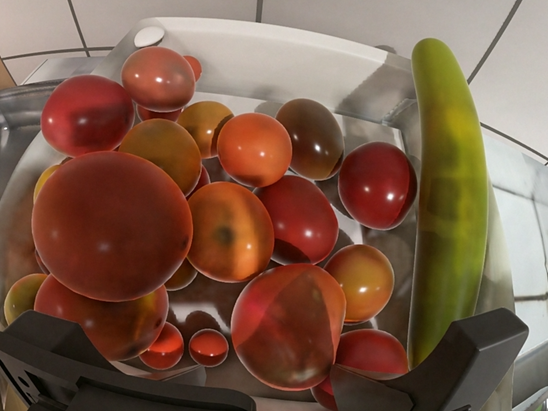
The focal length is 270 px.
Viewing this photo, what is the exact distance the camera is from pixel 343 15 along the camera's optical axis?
0.997ft

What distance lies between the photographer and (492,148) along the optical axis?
402 millimetres

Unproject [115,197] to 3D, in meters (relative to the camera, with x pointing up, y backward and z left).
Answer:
(0.003, -0.095, 0.062)

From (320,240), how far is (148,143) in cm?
13.2

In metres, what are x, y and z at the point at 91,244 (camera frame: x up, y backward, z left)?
(-0.015, -0.086, 0.068)

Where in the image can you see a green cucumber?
(455,176)

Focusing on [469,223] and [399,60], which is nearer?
[469,223]

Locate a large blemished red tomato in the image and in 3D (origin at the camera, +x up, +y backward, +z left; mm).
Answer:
[286,333], at (-62, -124, -6)

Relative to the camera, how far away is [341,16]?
30.6 centimetres

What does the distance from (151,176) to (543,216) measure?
2.022 ft

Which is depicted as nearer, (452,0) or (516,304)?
(452,0)

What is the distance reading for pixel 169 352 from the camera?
6.59 inches

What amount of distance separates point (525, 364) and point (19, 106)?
830 mm

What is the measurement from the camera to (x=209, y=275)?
0.532 feet

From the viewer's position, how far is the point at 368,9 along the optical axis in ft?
0.941

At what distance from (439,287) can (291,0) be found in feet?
1.219

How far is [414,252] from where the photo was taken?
263 mm

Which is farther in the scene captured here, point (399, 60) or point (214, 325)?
point (399, 60)

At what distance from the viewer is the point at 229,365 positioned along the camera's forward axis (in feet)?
0.643
